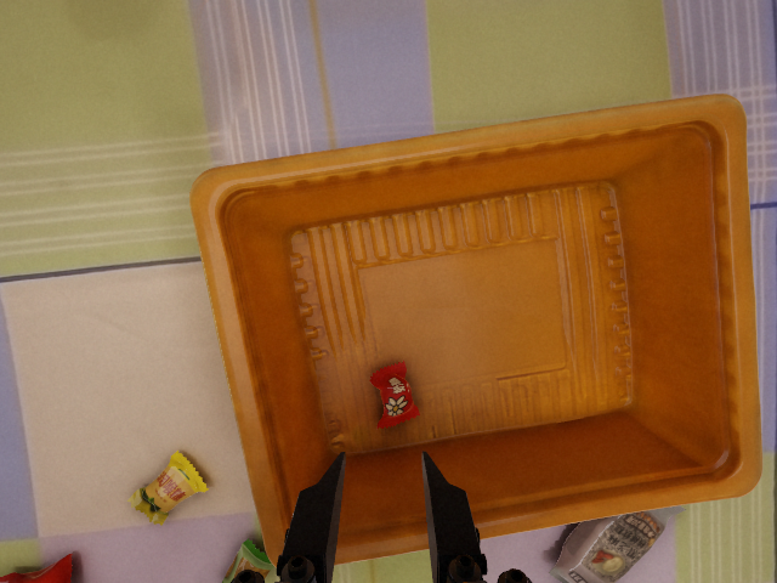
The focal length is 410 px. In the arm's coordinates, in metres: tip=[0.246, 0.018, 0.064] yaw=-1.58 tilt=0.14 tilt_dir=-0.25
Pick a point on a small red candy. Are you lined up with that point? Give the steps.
Small red candy: at (393, 409)
Going straight down, the gripper lands at: (381, 394)
Gap right in the image: about 0.007 m
Gap up in the image: about -0.003 m
Image right, in the arm's axes = (cos(yaw), sin(yaw)) = (cos(-1.58), sin(-1.58)) = (-0.009, -1.000)
Image up, in the arm's axes = (-sin(yaw), cos(yaw)) = (1.000, -0.009)
Move = gap right * image right + gap up * image up = 0.007 * (-0.009, -1.000) + (-0.003) * (1.000, -0.009) = (-0.003, -0.007) m
Goal = tip + move = (0.246, 0.018) + (-0.003, -0.007) = (0.243, 0.011) m
Length of the move = sqrt((-0.003)^2 + (-0.007)^2) = 0.008 m
Lined up (within 0.02 m)? 0.008 < 0.02, so yes
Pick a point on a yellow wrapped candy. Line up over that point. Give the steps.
Yellow wrapped candy: at (181, 476)
Going straight down, the gripper lands at: (381, 394)
Gap right in the image: about -0.125 m
Gap up in the image: about -0.049 m
Image right, in the arm's axes = (cos(yaw), sin(yaw)) = (cos(-1.58), sin(-1.58)) = (-0.009, -1.000)
Image up, in the arm's axes = (-sin(yaw), cos(yaw)) = (1.000, -0.009)
Move = gap right * image right + gap up * image up = -0.125 * (-0.009, -1.000) + (-0.049) * (1.000, -0.009) = (-0.048, 0.125) m
Goal = tip + move = (0.246, 0.018) + (-0.048, 0.125) = (0.198, 0.143) m
Length of the move = sqrt((-0.048)^2 + 0.125^2) = 0.134 m
Already lined up (within 0.02 m)? 0.134 >= 0.02, so no
